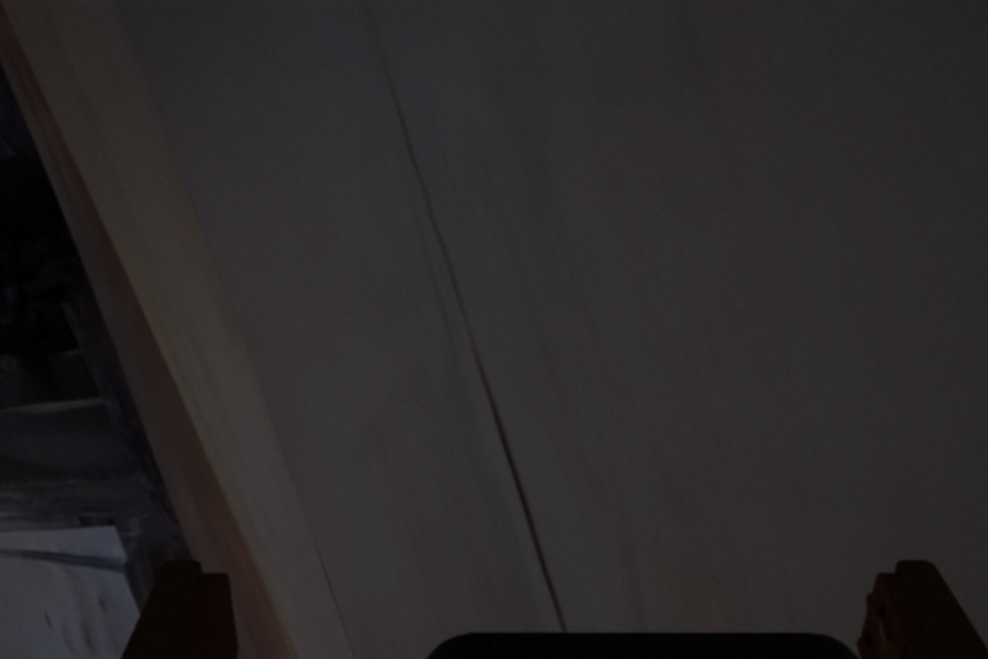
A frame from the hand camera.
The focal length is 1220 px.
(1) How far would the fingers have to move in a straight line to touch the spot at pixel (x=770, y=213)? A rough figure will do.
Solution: About 15cm
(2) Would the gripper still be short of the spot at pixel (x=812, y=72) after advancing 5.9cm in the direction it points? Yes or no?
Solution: Yes
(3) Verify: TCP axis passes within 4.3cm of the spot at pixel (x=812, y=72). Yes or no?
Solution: No
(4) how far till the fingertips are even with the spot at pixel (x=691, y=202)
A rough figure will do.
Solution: About 15cm
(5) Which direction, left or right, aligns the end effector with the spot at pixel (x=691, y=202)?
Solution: Right
